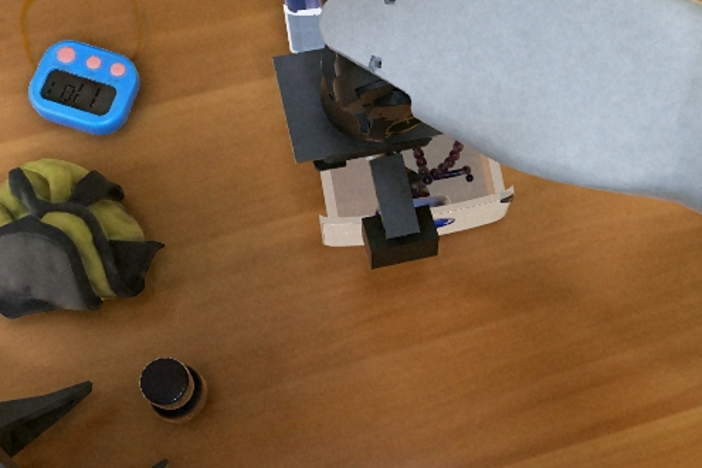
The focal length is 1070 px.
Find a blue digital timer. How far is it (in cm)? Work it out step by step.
Location: (74, 78)
Edges: (35, 71), (133, 103)
Apparent size = √((133 − 35)² + (103 − 71)²) = 103 px
Physical size ≈ 7.1 cm
Distance = focal length × physical size ÷ apparent size = 1070 × 7.1 ÷ 103 = 73.8 cm
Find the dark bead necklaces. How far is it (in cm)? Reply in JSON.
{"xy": [427, 176], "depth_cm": 75.9}
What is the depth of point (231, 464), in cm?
71.8
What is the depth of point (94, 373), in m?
0.725
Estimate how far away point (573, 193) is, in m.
0.784
